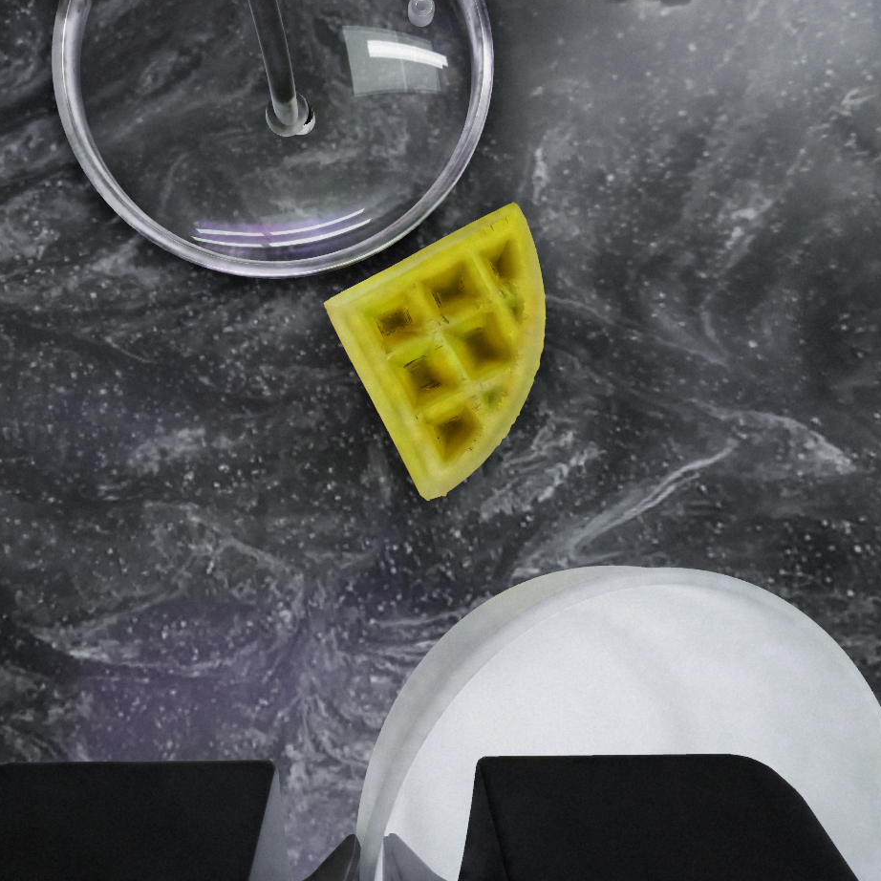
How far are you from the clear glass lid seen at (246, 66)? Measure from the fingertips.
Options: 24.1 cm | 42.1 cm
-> 24.1 cm
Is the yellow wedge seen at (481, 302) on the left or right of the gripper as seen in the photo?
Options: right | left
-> right
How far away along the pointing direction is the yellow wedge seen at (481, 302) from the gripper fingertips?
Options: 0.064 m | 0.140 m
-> 0.140 m
